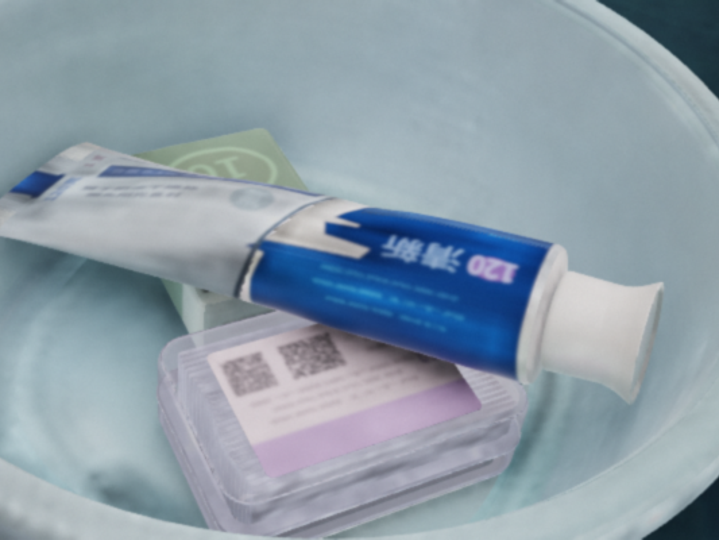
### How far is it from pixel (676, 330) over to pixel (119, 478)?
(A) 10.9 in
(B) 6.3 in
B

### Find the distance between pixel (321, 150) and the camera.
(A) 17.1 in
(B) 29.2 in
(C) 49.6 in
A

### farther from camera: pixel (119, 478) than pixel (714, 62)?
(A) No
(B) Yes
A

### Please report the distance between the lens and pixel (536, 344).
(A) 7.2 in
(B) 4.3 in
(C) 12.3 in
(D) 2.5 in
C

### How far are pixel (536, 344) and pixel (321, 150) from each other?
(A) 2.9 in
(B) 5.9 in
(C) 0.7 in
(D) 1.4 in
B

### Guess how far pixel (131, 263) is from the lens.
(A) 21.9 in
(B) 13.6 in
B

### Ranking pixel (430, 84) and pixel (676, 330) by distance from the camera, which comes out farther?
(A) pixel (430, 84)
(B) pixel (676, 330)
A

